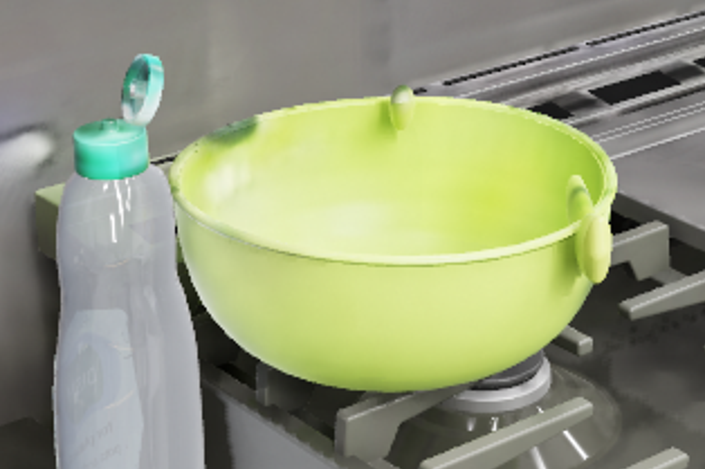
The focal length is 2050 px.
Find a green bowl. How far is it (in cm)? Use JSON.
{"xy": [510, 241], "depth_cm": 98.2}
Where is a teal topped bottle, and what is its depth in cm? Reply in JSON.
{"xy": [120, 366], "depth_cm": 84.5}
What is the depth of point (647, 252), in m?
1.049
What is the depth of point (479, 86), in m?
1.183
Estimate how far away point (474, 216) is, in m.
0.994
